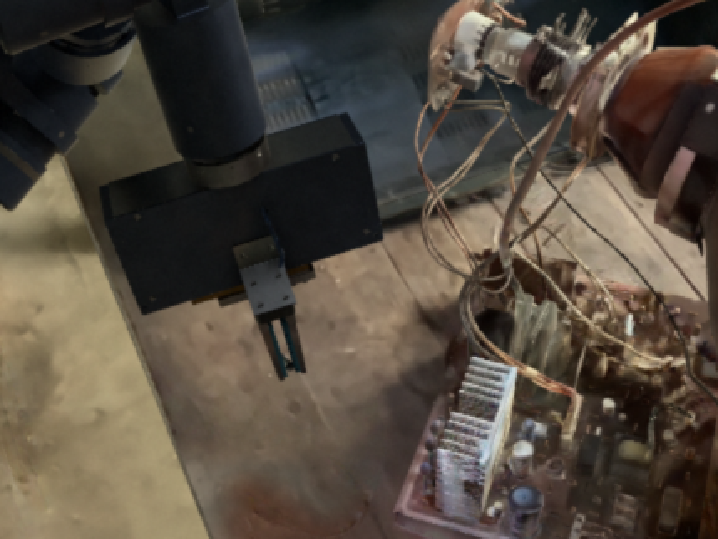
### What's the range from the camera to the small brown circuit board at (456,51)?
~0.659 m.

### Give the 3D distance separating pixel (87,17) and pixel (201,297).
~0.197 m.

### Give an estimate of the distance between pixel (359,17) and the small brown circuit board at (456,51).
~0.337 m.

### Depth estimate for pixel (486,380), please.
~0.698 m.

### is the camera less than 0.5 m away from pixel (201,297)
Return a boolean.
False

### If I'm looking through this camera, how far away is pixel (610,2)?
~1.018 m.

